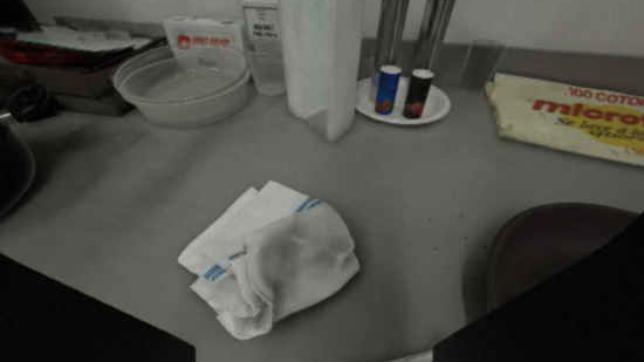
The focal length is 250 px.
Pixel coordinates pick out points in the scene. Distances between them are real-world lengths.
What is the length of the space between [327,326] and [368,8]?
0.65 metres

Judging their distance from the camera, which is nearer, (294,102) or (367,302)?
(367,302)

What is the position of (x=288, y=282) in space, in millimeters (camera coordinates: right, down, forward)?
(-33, 104, 258)

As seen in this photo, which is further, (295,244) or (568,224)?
(568,224)

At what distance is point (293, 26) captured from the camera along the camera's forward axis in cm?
43.1

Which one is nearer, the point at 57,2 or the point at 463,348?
the point at 463,348

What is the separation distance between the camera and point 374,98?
1.926ft

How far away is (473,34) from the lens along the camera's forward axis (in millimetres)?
584

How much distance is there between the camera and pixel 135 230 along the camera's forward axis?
0.35m

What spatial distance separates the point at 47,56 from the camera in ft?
1.79

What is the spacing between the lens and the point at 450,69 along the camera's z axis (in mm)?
628

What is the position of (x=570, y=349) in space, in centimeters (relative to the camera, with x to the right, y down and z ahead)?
(3.6, 2.4, 3.5)

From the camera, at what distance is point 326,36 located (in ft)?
1.20

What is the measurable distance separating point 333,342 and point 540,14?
29.33 inches

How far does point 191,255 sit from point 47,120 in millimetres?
527

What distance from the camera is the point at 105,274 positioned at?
303 mm

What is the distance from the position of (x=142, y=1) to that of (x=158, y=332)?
36.27 inches
